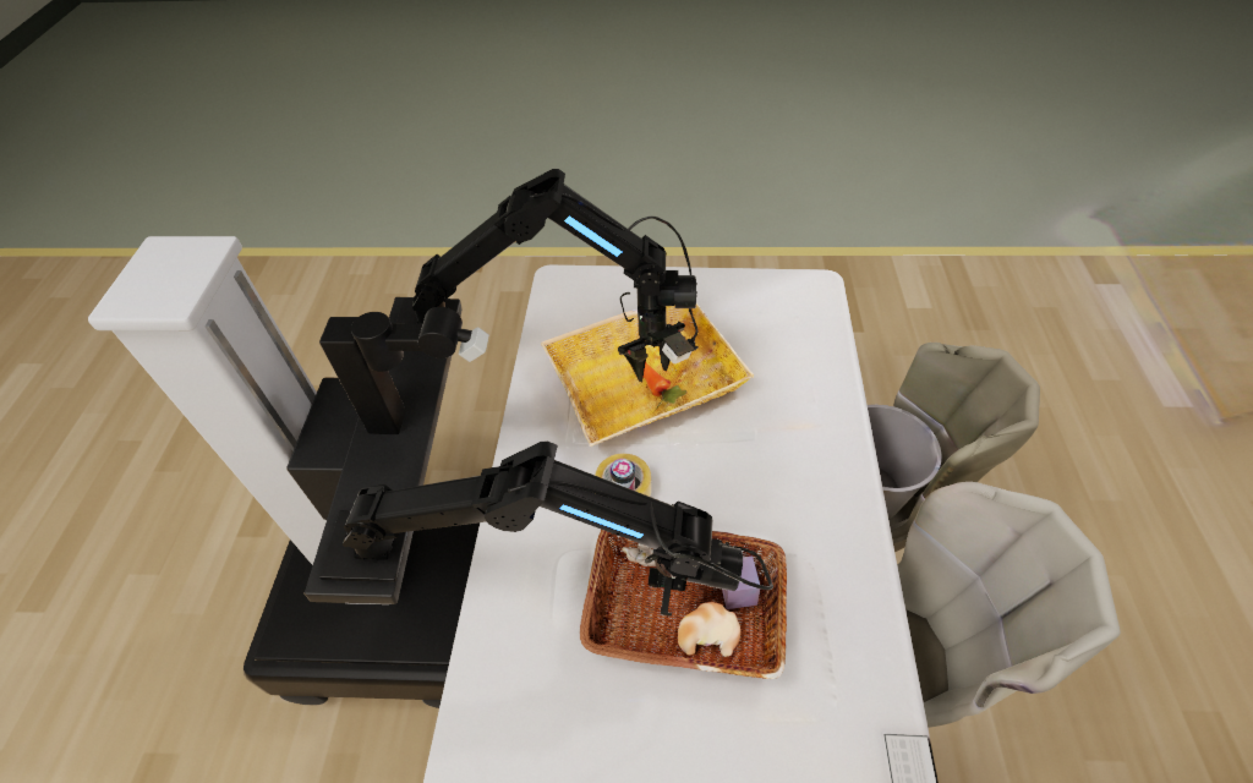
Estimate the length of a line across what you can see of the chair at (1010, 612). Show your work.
Physical size ≈ 34.5 cm
Opposite edges: (985, 484), (1026, 692)
Size in the image = √((1026 − 985)² + (692 − 484)²) = 212 px
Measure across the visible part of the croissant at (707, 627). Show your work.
Physical size ≈ 10.3 cm
Opposite edges: (679, 626), (740, 630)
Size in the image = √((740 − 679)² + (630 − 626)²) = 61 px
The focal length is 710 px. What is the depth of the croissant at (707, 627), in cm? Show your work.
Distance from the camera = focal length × physical size ÷ size in the image = 710 × 10.3 ÷ 61 = 119.9 cm
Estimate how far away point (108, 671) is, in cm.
197.9
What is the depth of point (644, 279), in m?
1.301
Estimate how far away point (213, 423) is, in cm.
120.6
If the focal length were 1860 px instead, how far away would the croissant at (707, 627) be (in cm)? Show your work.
Distance from the camera = focal length × physical size ÷ size in the image = 1860 × 10.3 ÷ 61 = 314.1 cm
